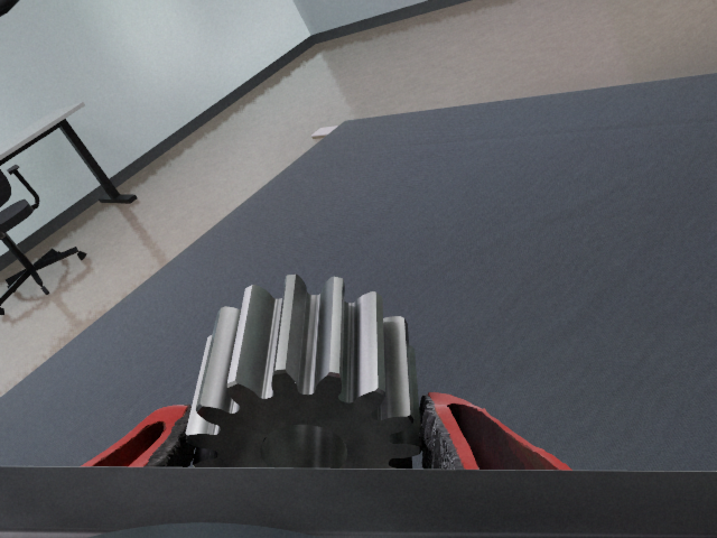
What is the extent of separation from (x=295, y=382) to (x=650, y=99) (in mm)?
661

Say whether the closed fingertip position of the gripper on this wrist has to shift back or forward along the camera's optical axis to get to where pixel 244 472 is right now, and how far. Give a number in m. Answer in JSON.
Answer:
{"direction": "back", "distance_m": 0.080}

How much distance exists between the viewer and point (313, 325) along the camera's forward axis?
0.445ft

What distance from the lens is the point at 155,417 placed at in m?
0.138

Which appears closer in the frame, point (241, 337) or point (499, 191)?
point (241, 337)

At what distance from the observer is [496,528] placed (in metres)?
0.053

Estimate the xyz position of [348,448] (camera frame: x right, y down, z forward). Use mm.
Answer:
(-2, 32, 132)

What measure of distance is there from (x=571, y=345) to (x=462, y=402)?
34.8 cm

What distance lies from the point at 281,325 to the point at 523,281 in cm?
43.9

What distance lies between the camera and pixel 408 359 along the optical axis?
0.138 metres

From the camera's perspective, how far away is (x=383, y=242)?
2.333 ft

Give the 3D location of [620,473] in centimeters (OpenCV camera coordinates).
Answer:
(2.2, 1.7, 6.3)

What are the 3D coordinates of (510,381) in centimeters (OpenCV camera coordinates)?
(9.5, 7.1, 46.3)

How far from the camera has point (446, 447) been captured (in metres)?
0.105

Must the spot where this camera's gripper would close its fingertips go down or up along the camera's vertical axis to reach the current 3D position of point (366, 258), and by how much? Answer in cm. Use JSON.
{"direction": "up", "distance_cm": 3.7}

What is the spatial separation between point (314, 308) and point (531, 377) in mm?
344

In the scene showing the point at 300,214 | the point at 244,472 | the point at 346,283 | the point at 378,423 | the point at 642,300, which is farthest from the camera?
the point at 300,214

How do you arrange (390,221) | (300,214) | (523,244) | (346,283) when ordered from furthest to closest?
1. (300,214)
2. (390,221)
3. (346,283)
4. (523,244)

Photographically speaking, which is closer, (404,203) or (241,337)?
(241,337)

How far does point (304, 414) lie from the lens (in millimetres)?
126

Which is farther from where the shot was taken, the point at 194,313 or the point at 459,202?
the point at 194,313

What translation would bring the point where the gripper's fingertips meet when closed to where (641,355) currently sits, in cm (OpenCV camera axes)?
(17.4, 2.4, 28.5)

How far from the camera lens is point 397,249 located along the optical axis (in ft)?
2.250

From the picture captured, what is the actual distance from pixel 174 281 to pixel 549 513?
87.6 cm

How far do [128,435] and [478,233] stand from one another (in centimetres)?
53.1

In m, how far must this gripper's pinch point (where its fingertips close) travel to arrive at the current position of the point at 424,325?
0.422

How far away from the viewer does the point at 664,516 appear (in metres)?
0.055
